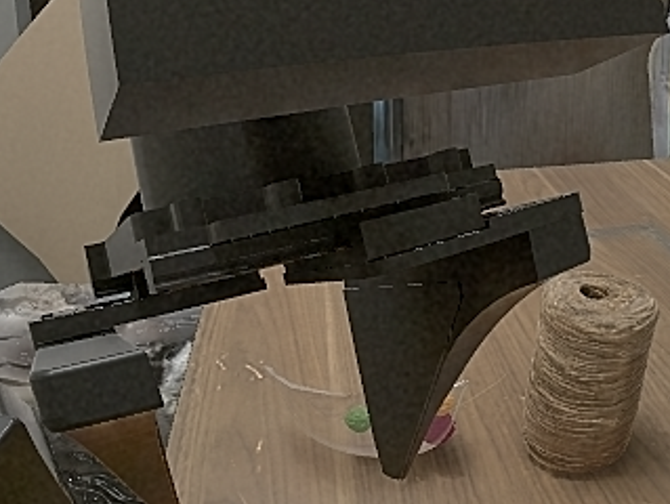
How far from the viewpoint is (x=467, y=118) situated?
202.3 centimetres

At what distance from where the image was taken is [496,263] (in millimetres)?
154

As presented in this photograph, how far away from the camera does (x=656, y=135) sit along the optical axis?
3.745ft

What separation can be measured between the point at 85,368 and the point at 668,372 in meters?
0.448

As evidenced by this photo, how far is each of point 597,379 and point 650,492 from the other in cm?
8.6

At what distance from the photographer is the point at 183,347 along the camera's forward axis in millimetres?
1495

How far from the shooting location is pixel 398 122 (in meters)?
2.041

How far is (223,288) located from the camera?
16.4cm

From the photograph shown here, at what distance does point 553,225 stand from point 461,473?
278 millimetres

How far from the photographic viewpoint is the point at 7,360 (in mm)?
1393

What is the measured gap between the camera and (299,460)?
40.4 centimetres

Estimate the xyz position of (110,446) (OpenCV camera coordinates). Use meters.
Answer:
(-0.048, 0.043, 0.134)

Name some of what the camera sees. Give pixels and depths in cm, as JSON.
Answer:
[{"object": "clear plastic packet", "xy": [320, 421], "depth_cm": 37.6}, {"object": "brown twine spool", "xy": [601, 307], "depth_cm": 33.4}]

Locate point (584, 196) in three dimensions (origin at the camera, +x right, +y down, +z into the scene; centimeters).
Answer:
(30.0, -6.1, 75.5)
